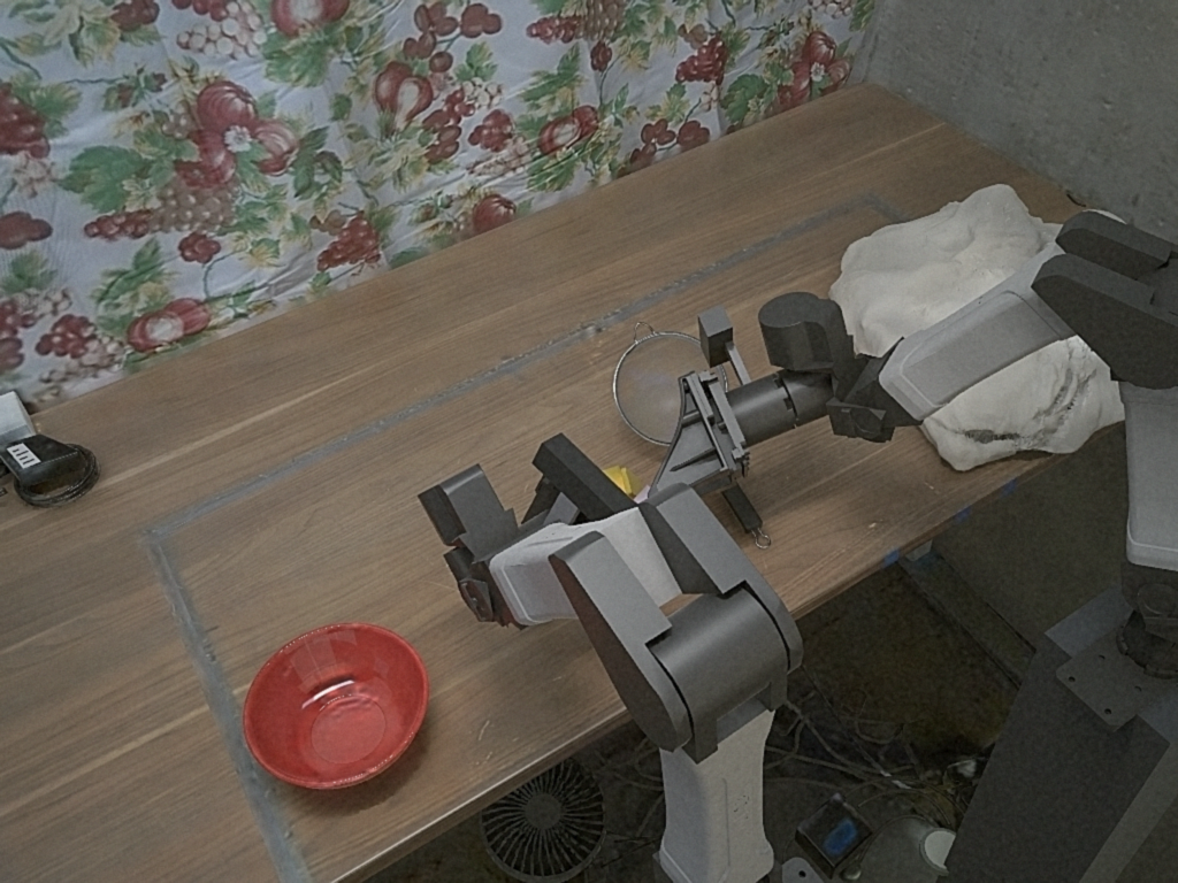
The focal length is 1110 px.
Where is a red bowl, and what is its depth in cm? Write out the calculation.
Location: (345, 693)
Endpoints: (269, 772), (403, 638)
Apparent size = √((403 − 269)² + (772 − 638)²) = 190 px
Real size ≈ 16.1 cm
Distance from the camera = focal length × real size / apparent size = 1110 × 16.1 / 190 = 94.1 cm
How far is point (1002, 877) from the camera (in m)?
1.31
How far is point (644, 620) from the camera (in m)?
0.59
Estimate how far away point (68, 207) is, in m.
1.22
